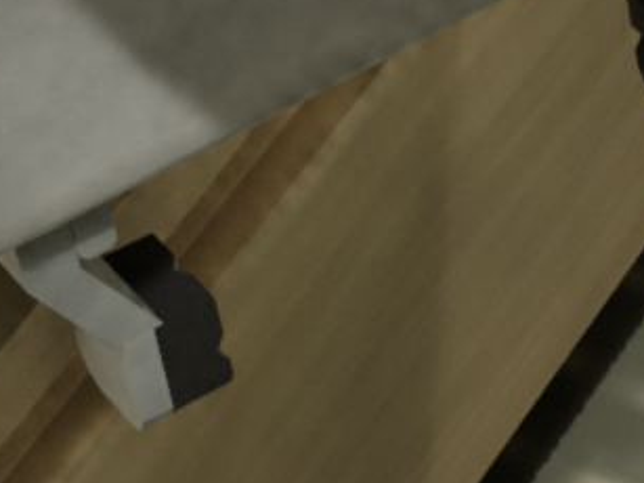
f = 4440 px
Compute the depth of the point at <552, 200> in camera coordinates. [millimetres] Return JSON.
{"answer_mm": 796}

Give me the depth of the point at <556, 131>. [millimetres] Return JSON.
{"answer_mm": 781}

how far away is the point at <556, 131> from the point at <313, 393>
[millimetres] Return JSON.
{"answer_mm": 86}

